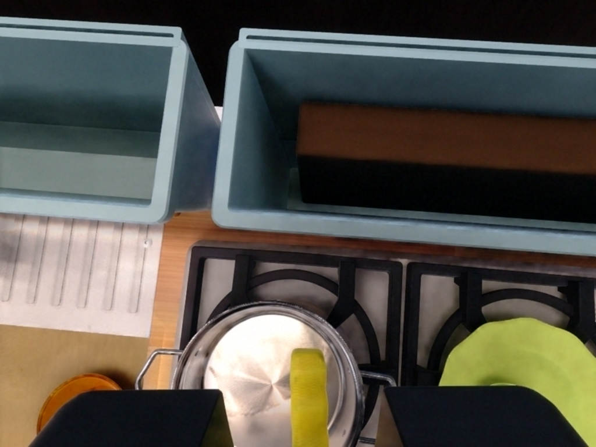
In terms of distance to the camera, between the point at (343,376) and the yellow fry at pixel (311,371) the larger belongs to the point at (343,376).
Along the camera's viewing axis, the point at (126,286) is 263mm out.
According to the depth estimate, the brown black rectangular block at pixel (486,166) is 127mm from the camera.
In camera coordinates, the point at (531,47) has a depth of 102mm.
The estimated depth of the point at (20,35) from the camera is 108mm.
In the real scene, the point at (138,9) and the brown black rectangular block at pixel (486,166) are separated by 315mm, point to point.
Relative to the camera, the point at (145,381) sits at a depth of 254mm.
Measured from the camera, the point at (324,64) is 110mm away.
